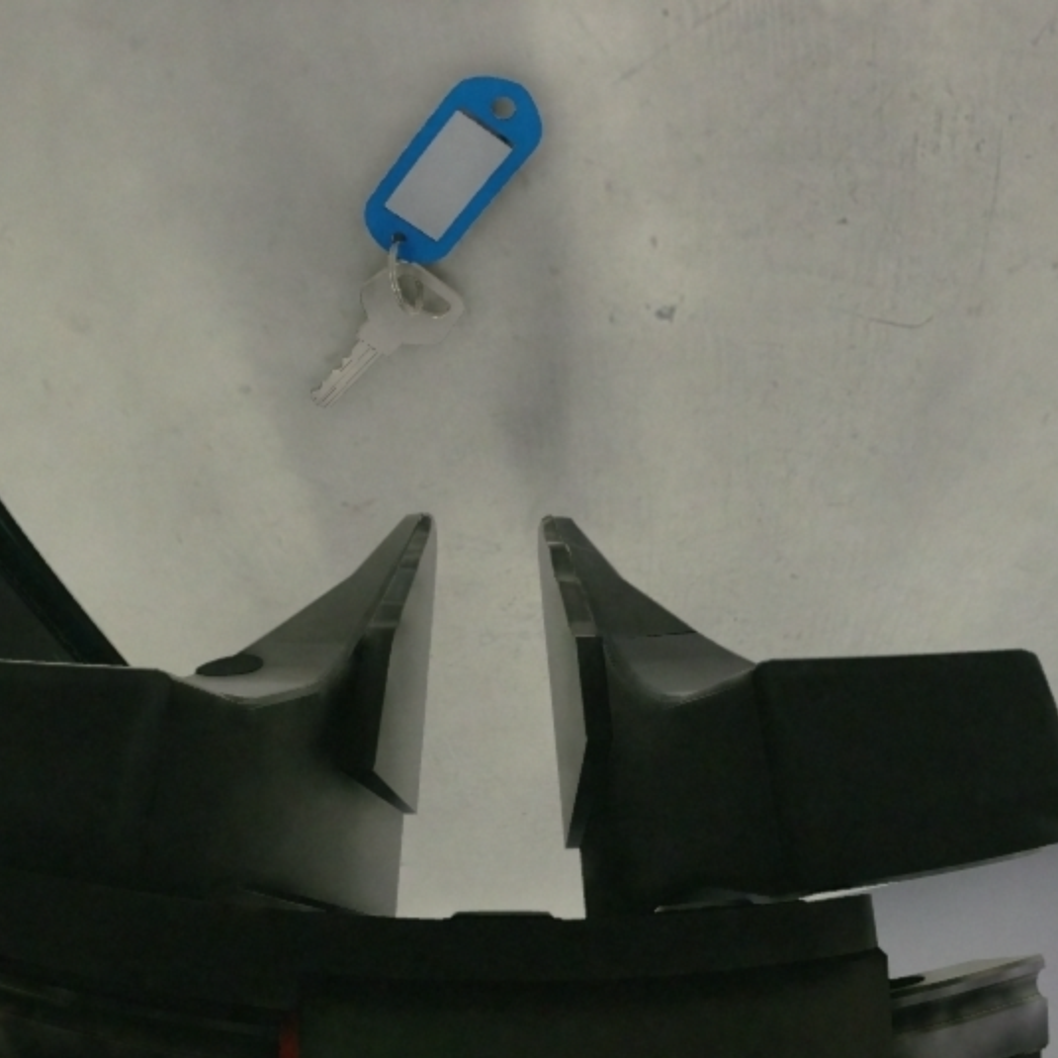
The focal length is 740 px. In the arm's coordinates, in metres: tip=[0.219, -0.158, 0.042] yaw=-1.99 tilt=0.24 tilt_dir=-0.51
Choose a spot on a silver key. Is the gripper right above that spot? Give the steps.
Silver key: at (368, 349)
Going straight down, the gripper lands at: (484, 349)
Gap right in the picture ≈ -0.029 m
Gap up in the picture ≈ 0.004 m
Picture right, in the arm's axes = (cos(yaw), sin(yaw)) = (cos(-1.99), sin(-1.99)) = (-0.407, -0.913)
Picture up, in the arm's axes = (-sin(yaw), cos(yaw)) = (0.913, -0.407)
Move = gap right × picture right + gap up × picture up = -0.029 × (-0.407, -0.913) + 0.004 × (0.913, -0.407) = (0.015, 0.025) m
Goal = tip + move = (0.219, -0.158) + (0.015, 0.025) = (0.234, -0.133) m
Length of the move = √(0.015² + 0.025²) = 0.029 m
Lined up (within 0.02 m)? 0.029 ≥ 0.02, so no
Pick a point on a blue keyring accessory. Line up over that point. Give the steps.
Blue keyring accessory: at (432, 224)
Going straight down, the gripper lands at: (484, 349)
Gap right in the picture ≈ -0.011 m
Gap up in the picture ≈ 0.038 m
Picture right, in the arm's axes = (cos(yaw), sin(yaw)) = (cos(-1.99), sin(-1.99)) = (-0.407, -0.913)
Picture up, in the arm's axes = (-sin(yaw), cos(yaw)) = (0.913, -0.407)
Move = gap right × picture right + gap up × picture up = -0.011 × (-0.407, -0.913) + 0.038 × (0.913, -0.407) = (0.039, -0.005) m
Goal = tip + move = (0.219, -0.158) + (0.039, -0.005) = (0.258, -0.163) m
Length of the move = √(0.039² + (-0.005)²) = 0.039 m
Lined up before the move (within 0.02 m)? 0.039 ≥ 0.02, so no
